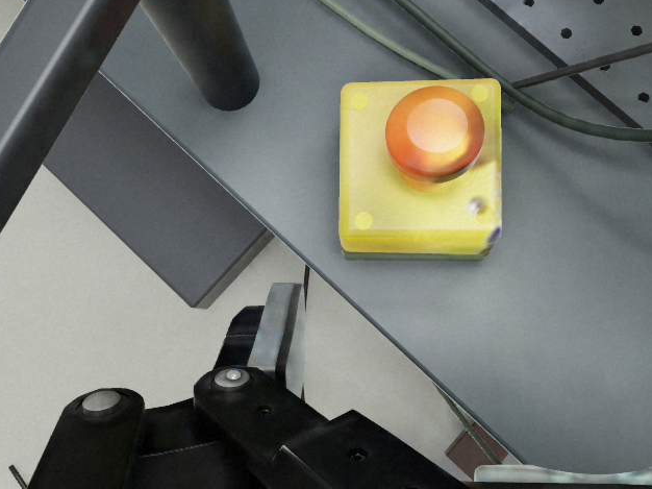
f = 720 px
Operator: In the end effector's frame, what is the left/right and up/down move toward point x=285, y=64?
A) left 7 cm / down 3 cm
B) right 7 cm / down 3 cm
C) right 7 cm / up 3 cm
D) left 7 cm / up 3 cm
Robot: D
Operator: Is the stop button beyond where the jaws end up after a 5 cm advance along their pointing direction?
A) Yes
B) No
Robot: A
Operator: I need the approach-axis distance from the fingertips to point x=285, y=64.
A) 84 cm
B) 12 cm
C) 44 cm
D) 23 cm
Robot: D
